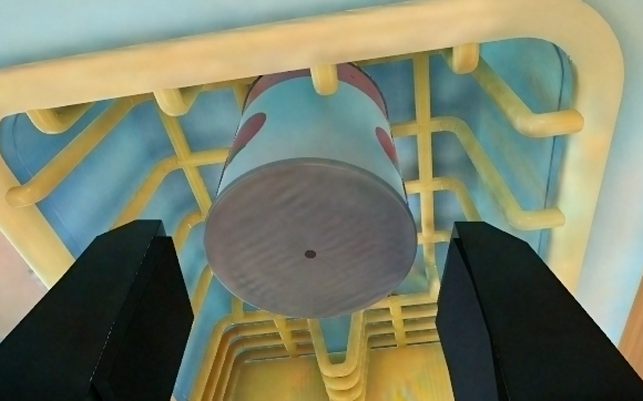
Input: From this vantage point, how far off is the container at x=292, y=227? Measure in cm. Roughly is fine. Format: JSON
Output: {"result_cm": 9}
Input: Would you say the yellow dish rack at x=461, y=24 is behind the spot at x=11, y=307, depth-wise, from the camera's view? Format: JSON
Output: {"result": false}
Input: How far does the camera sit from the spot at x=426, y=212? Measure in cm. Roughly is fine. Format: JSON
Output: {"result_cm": 17}
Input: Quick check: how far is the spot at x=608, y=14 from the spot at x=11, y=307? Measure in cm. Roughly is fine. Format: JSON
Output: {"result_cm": 23}
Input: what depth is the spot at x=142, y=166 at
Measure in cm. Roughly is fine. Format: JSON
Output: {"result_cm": 15}
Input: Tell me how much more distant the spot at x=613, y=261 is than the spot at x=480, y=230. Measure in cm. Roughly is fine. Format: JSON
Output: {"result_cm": 3}
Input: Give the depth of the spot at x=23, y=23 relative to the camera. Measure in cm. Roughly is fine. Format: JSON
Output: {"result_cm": 8}
